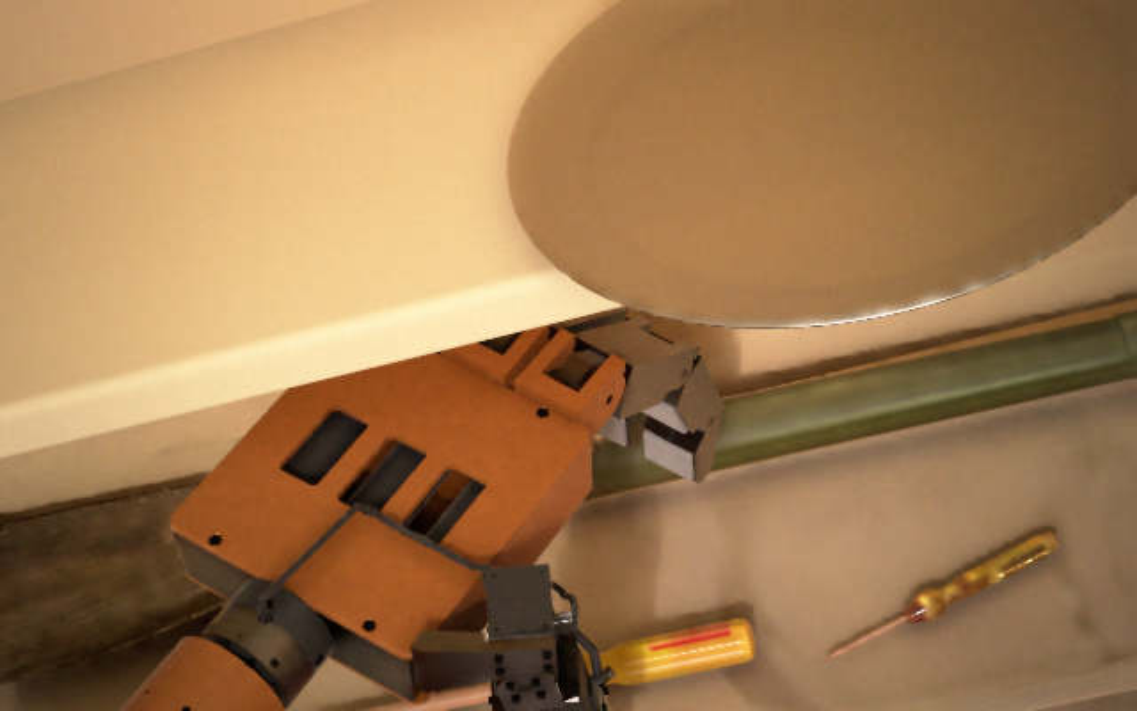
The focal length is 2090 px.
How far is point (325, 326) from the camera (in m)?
0.766
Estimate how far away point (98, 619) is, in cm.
104.2
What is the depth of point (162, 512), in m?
1.067
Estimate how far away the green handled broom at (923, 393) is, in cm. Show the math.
Real span ≈ 3.4 cm
Endpoints: (915, 357), (930, 424)
Span in the image = √((930 − 915)² + (424 − 357)²) = 69 px
Depth = focal length × real span ÷ span in the image = 2090 × 3.4 ÷ 69 = 103.0 cm
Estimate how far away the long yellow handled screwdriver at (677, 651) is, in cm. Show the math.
Real span ≈ 2.0 cm
Endpoints: (673, 631), (682, 675)
Span in the image = √((682 − 673)² + (675 − 631)²) = 45 px
Depth = focal length × real span ÷ span in the image = 2090 × 2.0 ÷ 45 = 92.9 cm
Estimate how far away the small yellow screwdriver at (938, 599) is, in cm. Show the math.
Real span ≈ 11.8 cm
Endpoints: (829, 654), (1058, 540)
Span in the image = √((1058 − 829)² + (654 − 540)²) = 256 px
Depth = focal length × real span ÷ span in the image = 2090 × 11.8 ÷ 256 = 96.3 cm
